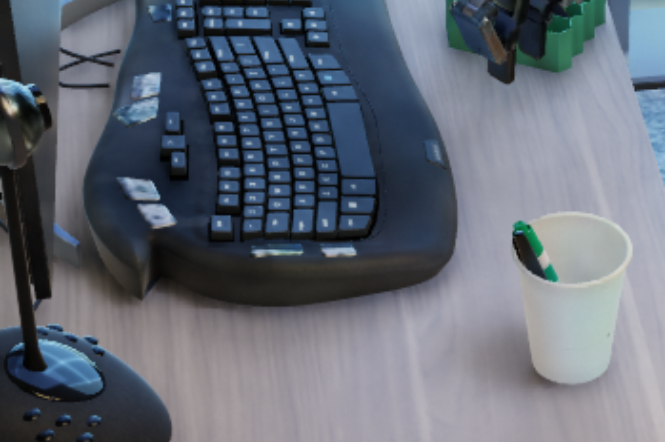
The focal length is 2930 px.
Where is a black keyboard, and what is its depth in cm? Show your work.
Position in the image: (220, 86)
Opposite edges: (105, 127), (437, 127)
Span in the image = 437 - 105 = 332 px
Real span ≈ 27.4 cm
Depth = focal length × real span / span in the image = 2930 × 27.4 / 332 = 241.8 cm
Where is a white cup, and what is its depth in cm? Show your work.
Position in the image: (559, 351)
Opposite edges: (564, 211), (596, 377)
Span in the image = √((596 - 564)² + (377 - 211)²) = 169 px
Real span ≈ 12.8 cm
Depth = focal length × real span / span in the image = 2930 × 12.8 / 169 = 221.9 cm
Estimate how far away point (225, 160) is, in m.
2.35
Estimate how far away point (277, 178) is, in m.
2.34
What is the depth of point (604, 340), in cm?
219.9
